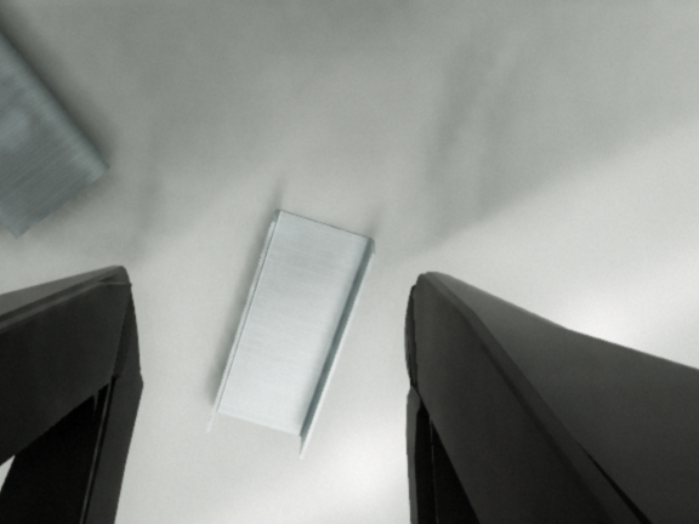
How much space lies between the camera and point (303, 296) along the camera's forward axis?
0.114m

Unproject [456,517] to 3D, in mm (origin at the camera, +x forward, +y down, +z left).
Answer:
(79, 23, -10)

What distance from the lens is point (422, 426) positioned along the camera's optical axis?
8.6 centimetres

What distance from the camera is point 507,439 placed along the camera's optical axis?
0.136 ft

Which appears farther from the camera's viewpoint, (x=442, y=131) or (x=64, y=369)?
(x=442, y=131)

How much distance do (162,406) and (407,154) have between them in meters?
0.047

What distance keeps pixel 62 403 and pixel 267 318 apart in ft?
0.152

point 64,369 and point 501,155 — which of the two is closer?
point 64,369

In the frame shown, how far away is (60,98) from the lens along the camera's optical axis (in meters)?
0.107

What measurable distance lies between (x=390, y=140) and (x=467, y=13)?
0.056ft

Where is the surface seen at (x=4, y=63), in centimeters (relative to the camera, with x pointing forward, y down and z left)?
(10.0, -2.2, 3.9)

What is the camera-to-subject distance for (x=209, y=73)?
0.106m

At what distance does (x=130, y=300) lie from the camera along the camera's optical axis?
0.094 metres

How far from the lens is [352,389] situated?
0.119 meters

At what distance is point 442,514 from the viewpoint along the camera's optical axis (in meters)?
0.079

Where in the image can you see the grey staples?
(300, 363)

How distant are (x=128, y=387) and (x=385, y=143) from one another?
0.042m
